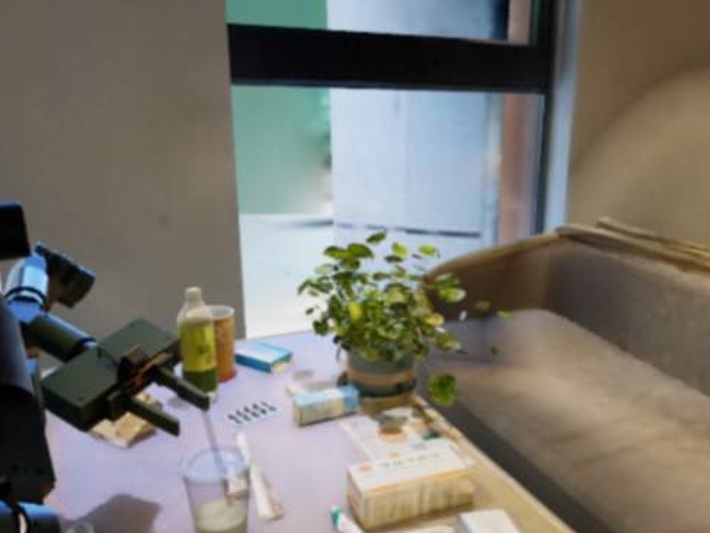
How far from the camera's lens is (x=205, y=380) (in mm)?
1144

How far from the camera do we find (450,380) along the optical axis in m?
1.015

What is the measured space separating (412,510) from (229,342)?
0.561m

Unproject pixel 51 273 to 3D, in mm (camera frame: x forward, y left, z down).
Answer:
(1150, 536, 13)

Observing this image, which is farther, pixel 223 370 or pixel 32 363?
pixel 223 370

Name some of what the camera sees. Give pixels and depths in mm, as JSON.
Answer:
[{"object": "green potted plant", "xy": [383, 345], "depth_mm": 1136}, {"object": "clear plastic cup", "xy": [221, 516], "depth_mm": 751}]

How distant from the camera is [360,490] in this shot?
2.637 feet

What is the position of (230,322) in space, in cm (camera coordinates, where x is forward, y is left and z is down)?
(124.0, 24.2, 11.0)

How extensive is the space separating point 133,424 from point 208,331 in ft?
0.642

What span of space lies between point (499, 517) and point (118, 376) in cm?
50.5

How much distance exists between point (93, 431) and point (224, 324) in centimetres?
29.5

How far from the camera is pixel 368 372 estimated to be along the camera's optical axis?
1.123 m

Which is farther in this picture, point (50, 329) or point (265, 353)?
point (265, 353)

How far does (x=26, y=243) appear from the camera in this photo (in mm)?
598

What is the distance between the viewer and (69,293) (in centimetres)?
117.5

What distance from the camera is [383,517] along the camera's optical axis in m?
0.805

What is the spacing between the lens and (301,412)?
105.9cm

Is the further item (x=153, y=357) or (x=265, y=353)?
(x=265, y=353)
